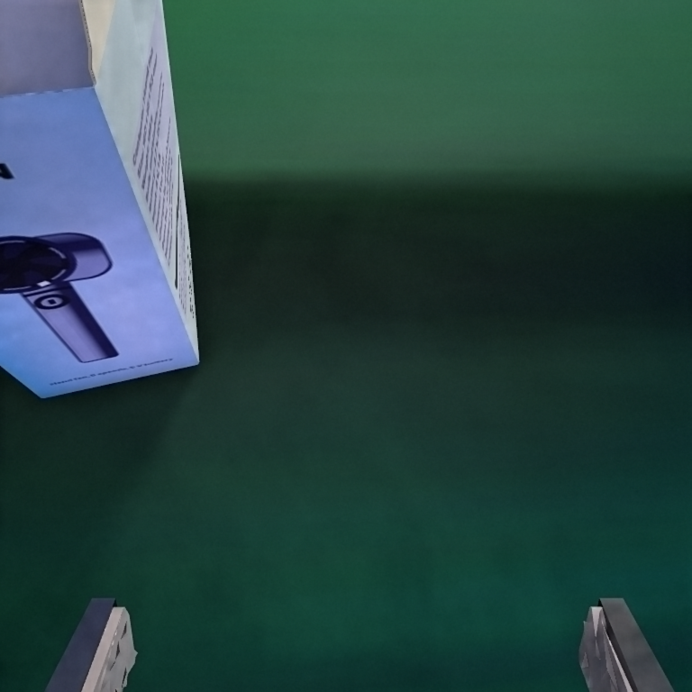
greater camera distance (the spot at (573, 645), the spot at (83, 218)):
spot at (573, 645)
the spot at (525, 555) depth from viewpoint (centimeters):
26.3
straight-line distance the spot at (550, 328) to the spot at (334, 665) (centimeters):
15.9
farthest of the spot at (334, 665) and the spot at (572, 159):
spot at (572, 159)
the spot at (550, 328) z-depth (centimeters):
29.7
